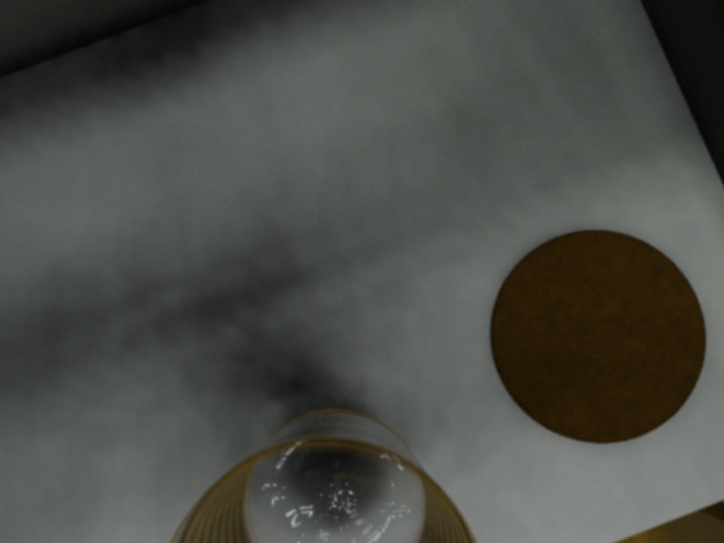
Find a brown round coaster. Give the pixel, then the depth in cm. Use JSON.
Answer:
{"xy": [632, 366], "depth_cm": 30.4}

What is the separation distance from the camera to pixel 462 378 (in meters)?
0.307

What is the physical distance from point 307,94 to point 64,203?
11.7 cm

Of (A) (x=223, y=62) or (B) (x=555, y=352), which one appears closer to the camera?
(B) (x=555, y=352)

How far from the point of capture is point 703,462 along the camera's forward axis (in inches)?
11.90

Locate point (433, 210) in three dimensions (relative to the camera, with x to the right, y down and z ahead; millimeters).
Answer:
(31, -27, 317)

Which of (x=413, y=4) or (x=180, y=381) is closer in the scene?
(x=180, y=381)

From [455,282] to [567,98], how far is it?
96mm

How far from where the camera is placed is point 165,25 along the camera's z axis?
0.328 metres

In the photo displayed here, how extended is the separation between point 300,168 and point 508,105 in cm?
9.6

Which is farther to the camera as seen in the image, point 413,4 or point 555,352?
point 413,4

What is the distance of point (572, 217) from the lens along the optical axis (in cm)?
31.6

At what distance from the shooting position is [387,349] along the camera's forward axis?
309 mm

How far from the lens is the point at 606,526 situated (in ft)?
0.980

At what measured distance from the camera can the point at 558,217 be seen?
316mm

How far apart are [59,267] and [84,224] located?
0.85 inches

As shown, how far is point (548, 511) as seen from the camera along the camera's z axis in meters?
0.300

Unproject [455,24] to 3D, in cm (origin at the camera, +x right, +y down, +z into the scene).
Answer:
(4.1, -11.0, 32.8)
